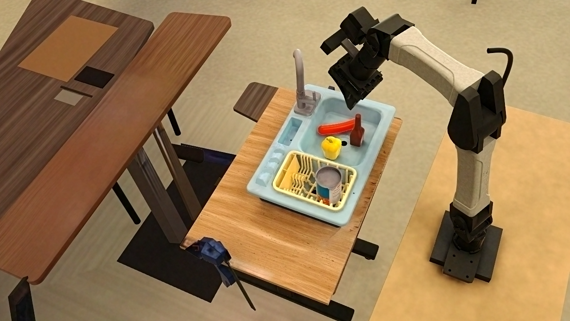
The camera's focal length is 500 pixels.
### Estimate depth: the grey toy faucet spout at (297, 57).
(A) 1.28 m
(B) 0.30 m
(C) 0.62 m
(A)

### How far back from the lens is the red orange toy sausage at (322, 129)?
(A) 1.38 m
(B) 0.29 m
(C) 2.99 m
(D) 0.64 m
(A)

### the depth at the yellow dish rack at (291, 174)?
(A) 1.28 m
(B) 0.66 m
(A)

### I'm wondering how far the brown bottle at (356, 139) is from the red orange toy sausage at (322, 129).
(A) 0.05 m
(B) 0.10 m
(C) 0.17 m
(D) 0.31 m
(B)

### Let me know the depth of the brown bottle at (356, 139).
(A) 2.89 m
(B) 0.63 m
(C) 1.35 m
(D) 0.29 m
(C)

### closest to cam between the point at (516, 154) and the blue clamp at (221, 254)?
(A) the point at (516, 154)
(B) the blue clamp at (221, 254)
(B)

